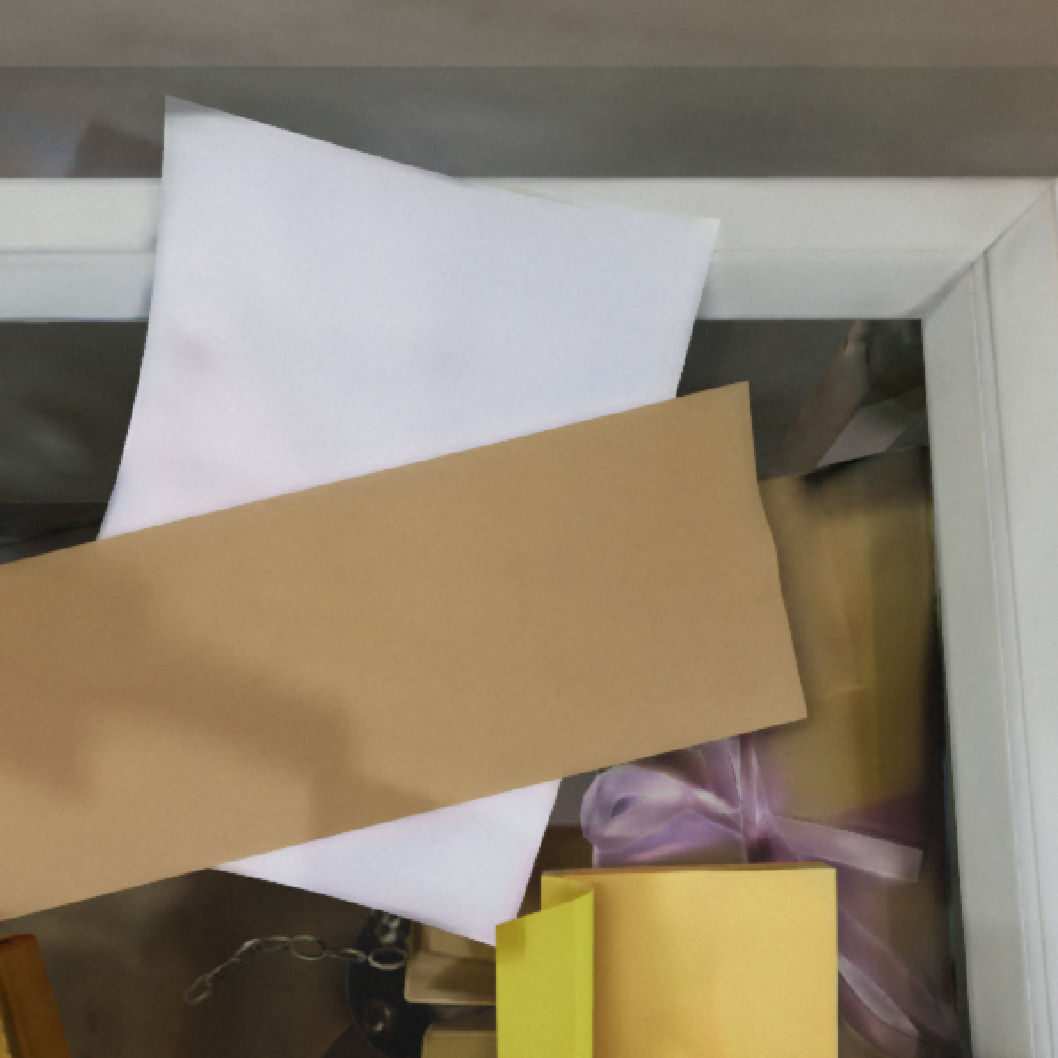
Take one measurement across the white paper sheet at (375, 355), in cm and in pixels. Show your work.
True size ≈ 16.3 cm
Endpoints: (149, 320), (662, 400)
Apparent size = √((662 - 149)² + (400 - 320)²) = 519 px
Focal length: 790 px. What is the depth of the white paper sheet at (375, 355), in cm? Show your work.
Distance = focal length · true size / apparent size = 790 · 16.3 / 519 = 24.8 cm
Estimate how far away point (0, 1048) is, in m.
0.206
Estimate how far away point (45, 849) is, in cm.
23.1
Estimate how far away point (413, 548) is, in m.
0.245
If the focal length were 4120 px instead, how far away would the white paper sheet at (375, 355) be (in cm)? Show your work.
Distance = focal length · true size / apparent size = 4120 · 16.3 / 519 = 129.4 cm
